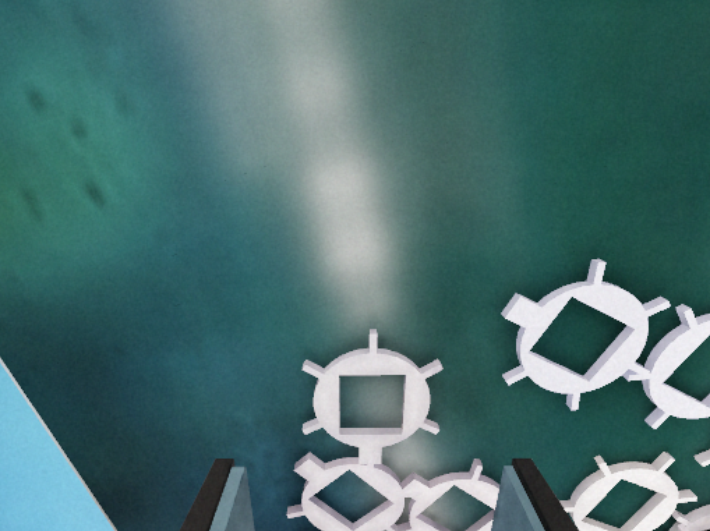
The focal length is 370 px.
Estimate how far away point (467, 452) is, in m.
0.130
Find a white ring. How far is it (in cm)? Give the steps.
Position in the image: (361, 360)
Endpoints: (314, 396), (429, 396)
Apparent size = 429 − 314 = 115 px
True size ≈ 3.7 cm
Distance from the camera = focal length × true size / apparent size = 370 × 3.7 / 115 = 11.9 cm
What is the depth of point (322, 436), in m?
0.127
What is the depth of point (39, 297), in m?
0.108
